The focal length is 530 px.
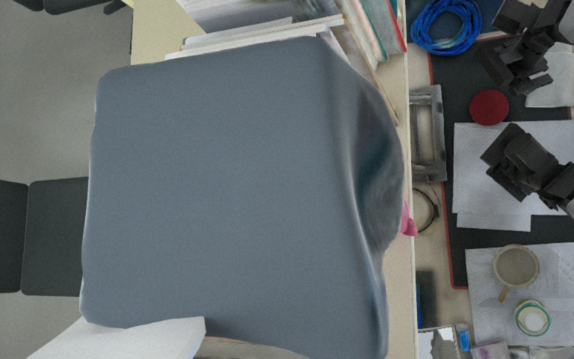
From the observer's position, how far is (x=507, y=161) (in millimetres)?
1069

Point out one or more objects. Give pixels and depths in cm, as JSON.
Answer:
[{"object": "grey metal laptop stand", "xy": [439, 171], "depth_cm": 125.2}, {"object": "patterned ceramic cup", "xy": [519, 269], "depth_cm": 115.5}, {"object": "blue cable coil", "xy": [471, 6], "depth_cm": 126.7}, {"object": "book", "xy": [379, 16], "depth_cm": 73.5}, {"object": "black desk mat", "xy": [466, 74], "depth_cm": 127.2}, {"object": "red round coaster", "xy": [480, 107], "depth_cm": 124.0}]

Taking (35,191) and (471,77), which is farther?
(35,191)

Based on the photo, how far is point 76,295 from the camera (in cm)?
199.0

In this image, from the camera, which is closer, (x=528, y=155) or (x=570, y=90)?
(x=528, y=155)

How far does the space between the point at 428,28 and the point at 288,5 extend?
0.768 m

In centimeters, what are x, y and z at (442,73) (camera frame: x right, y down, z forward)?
(38.0, -25.8, 129.5)

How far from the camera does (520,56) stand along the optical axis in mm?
1054

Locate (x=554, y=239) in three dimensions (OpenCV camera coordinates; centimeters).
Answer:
(57.5, 13.0, 114.5)

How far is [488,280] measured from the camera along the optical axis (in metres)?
1.181

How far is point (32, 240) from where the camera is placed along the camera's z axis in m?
2.111

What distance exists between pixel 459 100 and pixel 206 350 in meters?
0.929

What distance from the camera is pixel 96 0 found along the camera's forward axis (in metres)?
2.202

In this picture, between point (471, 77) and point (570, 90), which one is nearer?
point (570, 90)

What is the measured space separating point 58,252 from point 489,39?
66.35 inches

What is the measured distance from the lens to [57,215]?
6.818 ft

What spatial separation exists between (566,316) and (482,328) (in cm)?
17.0

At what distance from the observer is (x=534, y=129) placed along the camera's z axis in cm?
119.1
